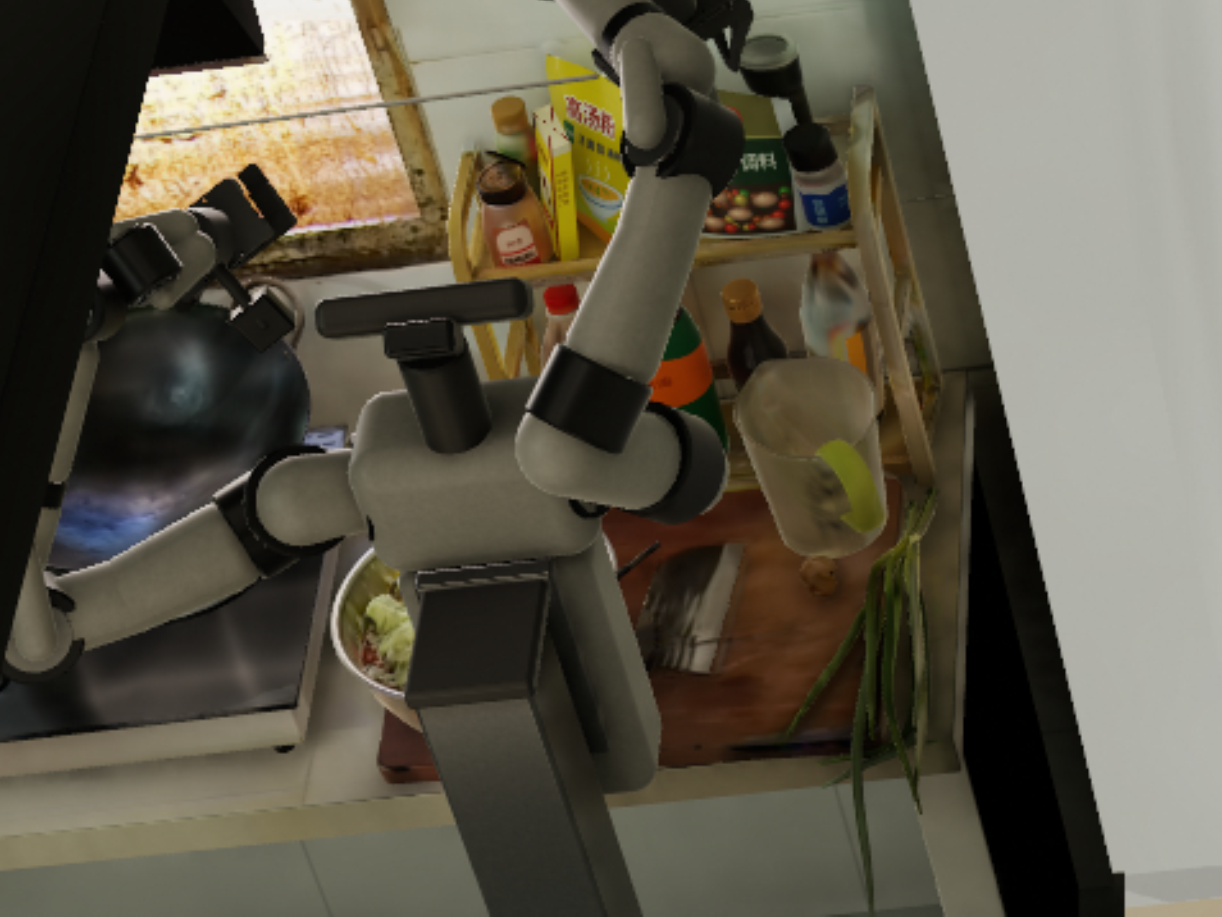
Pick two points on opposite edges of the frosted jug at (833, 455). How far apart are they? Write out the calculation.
Actual size ≈ 12.5 cm
Opposite edges: (751, 462), (881, 452)
Size in pixels = √((881 - 751)² + (462 - 452)²) = 130 px
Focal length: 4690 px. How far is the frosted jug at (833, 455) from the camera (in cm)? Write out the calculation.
Depth = focal length × actual size / size in pixels = 4690 × 12.5 / 130 = 451.0 cm
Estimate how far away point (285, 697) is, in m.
4.387
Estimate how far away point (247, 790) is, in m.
4.443
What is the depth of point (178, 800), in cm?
445.0
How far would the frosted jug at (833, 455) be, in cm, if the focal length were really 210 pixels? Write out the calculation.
Depth = focal length × actual size / size in pixels = 210 × 12.5 / 130 = 20.2 cm
